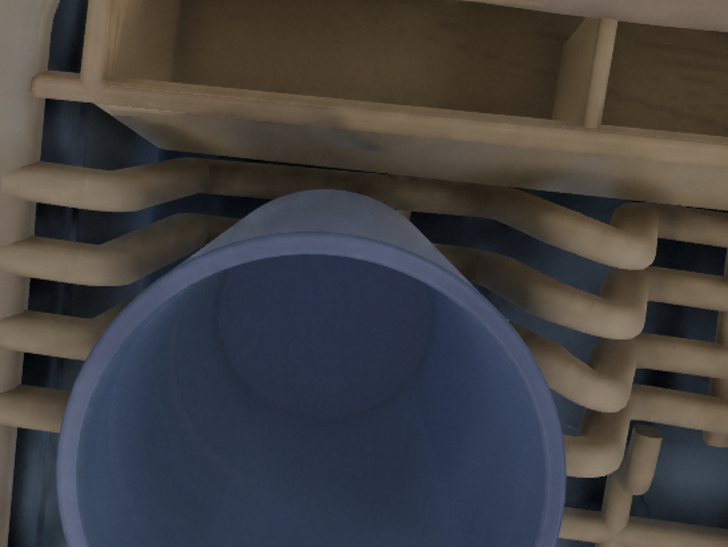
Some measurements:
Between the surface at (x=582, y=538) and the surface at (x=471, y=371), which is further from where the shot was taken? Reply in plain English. Seen from the camera, of the surface at (x=471, y=371) and the surface at (x=582, y=538) the further one is the surface at (x=582, y=538).
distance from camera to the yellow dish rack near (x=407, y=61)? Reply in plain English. In camera coordinates, the yellow dish rack near (x=407, y=61) has a depth of 0.239 m.
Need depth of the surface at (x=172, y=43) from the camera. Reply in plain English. The surface at (x=172, y=43) sits 0.236 m from the camera.
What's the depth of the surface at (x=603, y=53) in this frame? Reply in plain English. The depth of the surface at (x=603, y=53) is 0.198 m.
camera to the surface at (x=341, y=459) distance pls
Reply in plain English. From where the picture was taken, the surface at (x=341, y=459) is about 0.233 m away.
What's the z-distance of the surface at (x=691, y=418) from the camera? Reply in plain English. From the look of it, the surface at (x=691, y=418) is 0.243 m from the camera.
